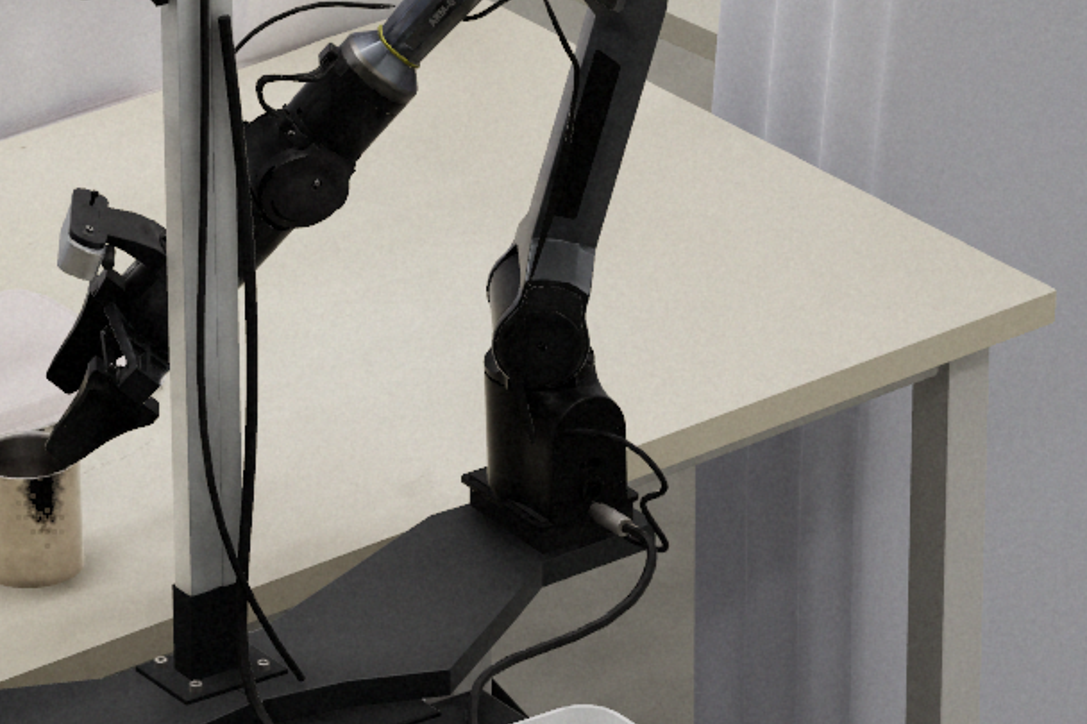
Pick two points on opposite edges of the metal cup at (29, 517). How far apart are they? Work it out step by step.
True size ≈ 10.5 cm
Edge pixels: (24, 430), (33, 587)
Size in pixels = √((33 − 24)² + (587 − 430)²) = 157 px
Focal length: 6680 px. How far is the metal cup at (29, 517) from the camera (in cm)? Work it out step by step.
Depth = focal length × true size / size in pixels = 6680 × 10.5 / 157 = 446.8 cm
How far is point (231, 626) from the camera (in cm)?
415.0
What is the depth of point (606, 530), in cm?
433.3
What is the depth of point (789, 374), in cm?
460.2
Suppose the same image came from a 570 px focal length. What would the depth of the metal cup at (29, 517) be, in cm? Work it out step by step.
Depth = focal length × true size / size in pixels = 570 × 10.5 / 157 = 38.1 cm
